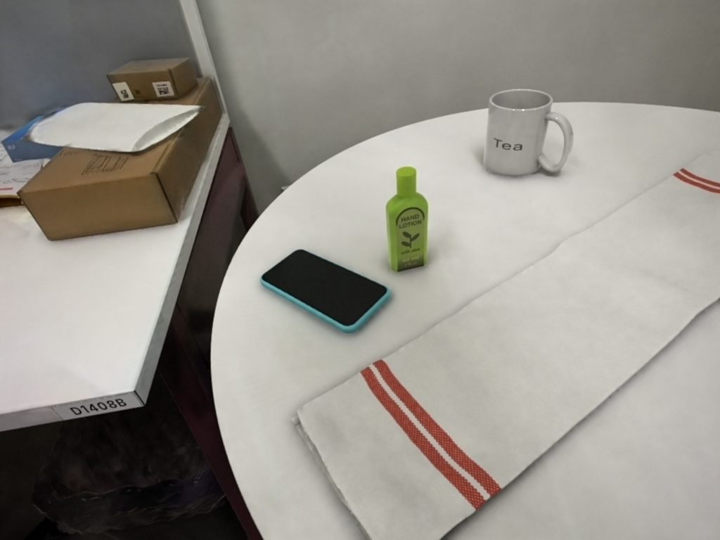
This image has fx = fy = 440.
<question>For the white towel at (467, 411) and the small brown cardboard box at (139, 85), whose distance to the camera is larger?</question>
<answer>the small brown cardboard box</answer>
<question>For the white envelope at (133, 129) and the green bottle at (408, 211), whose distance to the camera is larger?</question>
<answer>the white envelope</answer>
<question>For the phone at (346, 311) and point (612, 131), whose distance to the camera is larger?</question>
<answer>point (612, 131)</answer>
